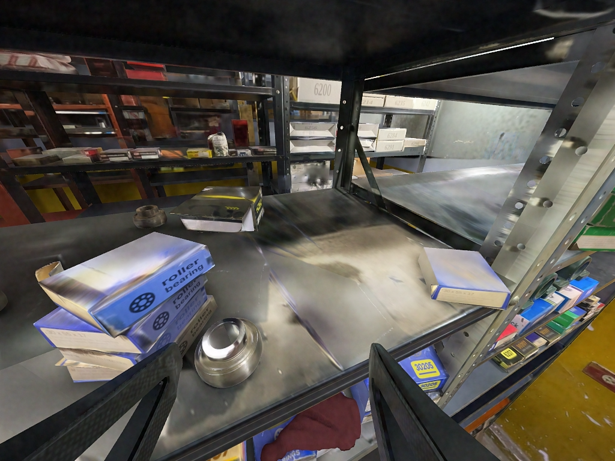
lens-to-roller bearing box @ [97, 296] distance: 0.113 metres
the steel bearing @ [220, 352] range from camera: 0.139 metres
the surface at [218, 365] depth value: 0.142 metres
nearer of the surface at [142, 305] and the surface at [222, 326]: The surface at [142, 305]
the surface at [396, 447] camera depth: 0.069 metres
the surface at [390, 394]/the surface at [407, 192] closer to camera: The surface at [390, 394]
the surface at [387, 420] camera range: 0.074 metres
